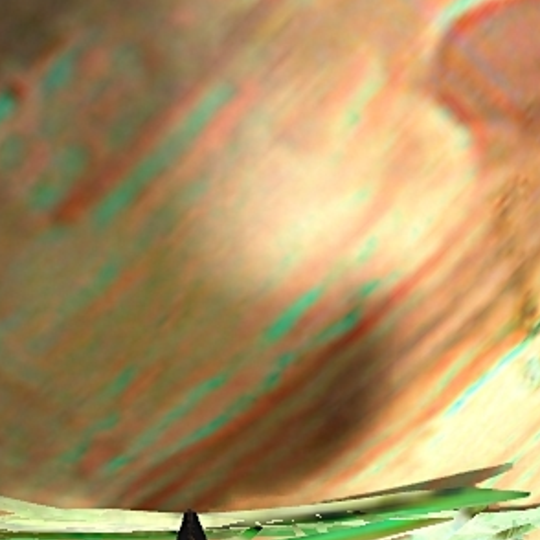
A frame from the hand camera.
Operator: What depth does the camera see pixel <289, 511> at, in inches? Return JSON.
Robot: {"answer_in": 4}
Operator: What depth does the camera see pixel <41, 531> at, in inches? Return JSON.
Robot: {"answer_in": 3}
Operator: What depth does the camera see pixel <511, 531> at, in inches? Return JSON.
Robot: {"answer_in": 4}
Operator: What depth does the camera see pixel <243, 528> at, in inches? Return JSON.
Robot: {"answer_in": 4}
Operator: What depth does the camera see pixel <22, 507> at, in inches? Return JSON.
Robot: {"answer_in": 3}
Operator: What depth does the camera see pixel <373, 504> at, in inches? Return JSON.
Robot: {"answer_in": 4}
